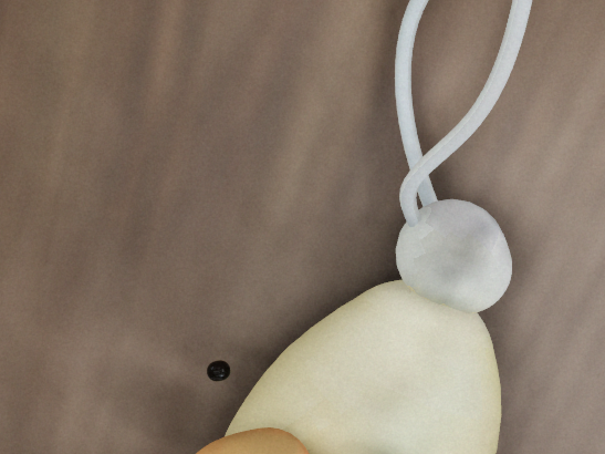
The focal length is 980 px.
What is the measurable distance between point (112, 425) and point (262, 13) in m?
0.059

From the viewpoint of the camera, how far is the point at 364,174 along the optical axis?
11.9 cm

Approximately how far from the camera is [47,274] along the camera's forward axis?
0.123 meters

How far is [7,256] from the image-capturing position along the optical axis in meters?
0.121

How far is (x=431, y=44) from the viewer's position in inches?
4.45

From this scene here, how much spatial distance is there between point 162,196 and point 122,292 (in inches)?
0.57

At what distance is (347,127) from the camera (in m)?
0.116

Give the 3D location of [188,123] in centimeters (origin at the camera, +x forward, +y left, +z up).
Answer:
(11.6, 1.3, 1.2)

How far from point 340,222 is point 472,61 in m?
0.024

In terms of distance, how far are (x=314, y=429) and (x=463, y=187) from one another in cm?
3.5

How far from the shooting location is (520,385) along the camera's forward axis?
13.2cm

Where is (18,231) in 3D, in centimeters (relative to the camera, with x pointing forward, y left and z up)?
(12.0, 3.6, -0.1)

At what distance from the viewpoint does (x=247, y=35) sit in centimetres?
11.2

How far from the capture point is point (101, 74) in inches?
4.44

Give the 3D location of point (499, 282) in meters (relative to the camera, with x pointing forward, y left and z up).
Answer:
(0.109, -0.022, -0.006)

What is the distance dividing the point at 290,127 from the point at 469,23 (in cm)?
2.3

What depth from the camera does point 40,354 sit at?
0.127 metres

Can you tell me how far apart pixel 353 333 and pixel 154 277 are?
0.029 meters
